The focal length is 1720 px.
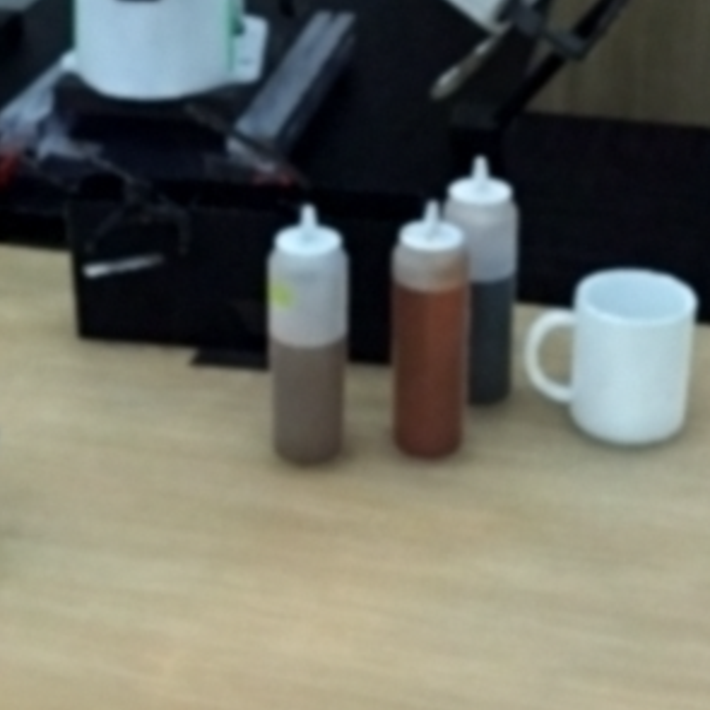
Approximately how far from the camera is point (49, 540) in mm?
1044

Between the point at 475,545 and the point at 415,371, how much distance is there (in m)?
0.119

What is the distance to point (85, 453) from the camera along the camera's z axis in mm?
1130

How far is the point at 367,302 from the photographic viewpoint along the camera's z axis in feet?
3.957

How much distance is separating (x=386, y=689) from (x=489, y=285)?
1.031 feet

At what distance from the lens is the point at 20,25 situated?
6.168 ft

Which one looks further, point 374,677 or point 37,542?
point 37,542

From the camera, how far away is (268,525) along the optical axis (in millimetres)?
1058

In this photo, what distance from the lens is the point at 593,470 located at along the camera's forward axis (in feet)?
3.650

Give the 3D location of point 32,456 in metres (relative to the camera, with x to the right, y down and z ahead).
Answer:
(-0.210, 0.065, 1.127)

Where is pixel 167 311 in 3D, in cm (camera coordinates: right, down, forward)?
(-13.5, -3.1, 123.9)

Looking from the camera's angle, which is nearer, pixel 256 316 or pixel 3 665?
pixel 3 665

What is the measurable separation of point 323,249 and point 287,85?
0.610 m

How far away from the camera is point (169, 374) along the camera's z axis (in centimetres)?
122.2

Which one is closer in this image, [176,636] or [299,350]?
[176,636]

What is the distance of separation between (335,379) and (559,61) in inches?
21.03

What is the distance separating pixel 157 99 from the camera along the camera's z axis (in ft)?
5.023
